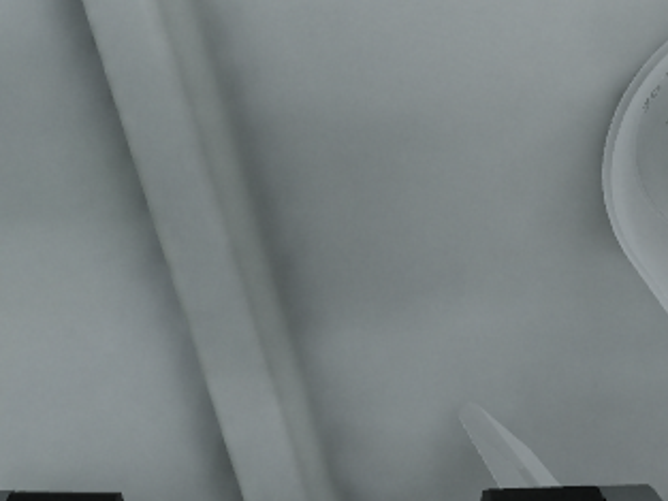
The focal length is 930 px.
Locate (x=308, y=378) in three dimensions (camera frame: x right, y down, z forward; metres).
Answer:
(-0.006, 0.027, 0.208)

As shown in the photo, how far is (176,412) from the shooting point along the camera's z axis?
0.722 ft

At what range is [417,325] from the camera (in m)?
0.208

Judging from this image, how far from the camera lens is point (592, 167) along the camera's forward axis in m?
0.196

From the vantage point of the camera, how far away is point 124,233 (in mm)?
202

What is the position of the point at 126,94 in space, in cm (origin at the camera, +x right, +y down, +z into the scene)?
(-3.6, -2.7, 15.8)

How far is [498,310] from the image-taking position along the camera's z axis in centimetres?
20.8

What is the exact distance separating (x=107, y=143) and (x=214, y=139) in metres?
0.034

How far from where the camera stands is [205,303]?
17.4 cm

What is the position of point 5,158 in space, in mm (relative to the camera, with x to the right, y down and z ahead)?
(-70, -20, 194)

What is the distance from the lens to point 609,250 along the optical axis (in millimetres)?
204

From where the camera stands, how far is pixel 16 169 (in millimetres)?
195

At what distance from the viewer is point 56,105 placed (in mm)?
190
